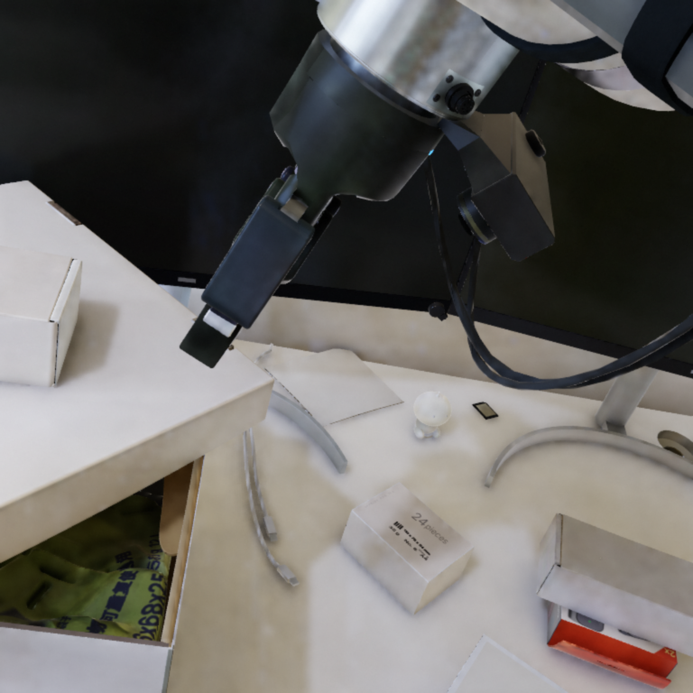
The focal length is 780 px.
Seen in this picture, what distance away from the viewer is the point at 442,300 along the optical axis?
904 mm

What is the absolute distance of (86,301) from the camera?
57.8 centimetres

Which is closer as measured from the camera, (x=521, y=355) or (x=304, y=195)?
(x=304, y=195)

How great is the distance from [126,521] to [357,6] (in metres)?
0.42

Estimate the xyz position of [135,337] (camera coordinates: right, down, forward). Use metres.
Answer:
(-0.150, -0.006, 0.559)

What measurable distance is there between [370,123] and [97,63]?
0.42 meters

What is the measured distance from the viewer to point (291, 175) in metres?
0.37

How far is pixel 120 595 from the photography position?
0.52m

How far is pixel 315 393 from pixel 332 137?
0.70 m

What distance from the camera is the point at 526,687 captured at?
66.8 cm

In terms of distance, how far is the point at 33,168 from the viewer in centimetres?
71.6

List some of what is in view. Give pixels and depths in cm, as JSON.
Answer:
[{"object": "small box", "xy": [400, 550], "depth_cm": 78.8}, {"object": "white box", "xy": [587, 566], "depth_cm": 77.8}, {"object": "short white cable", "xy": [293, 580], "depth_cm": 77.0}]

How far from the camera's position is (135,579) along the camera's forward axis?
20.67 inches

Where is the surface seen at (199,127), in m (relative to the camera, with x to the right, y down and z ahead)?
(-0.136, -0.203, 0.727)

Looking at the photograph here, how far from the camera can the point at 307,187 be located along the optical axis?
1.211 feet

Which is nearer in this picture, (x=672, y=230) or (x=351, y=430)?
(x=672, y=230)

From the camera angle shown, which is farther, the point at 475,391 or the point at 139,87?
the point at 475,391

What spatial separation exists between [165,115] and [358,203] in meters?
0.21
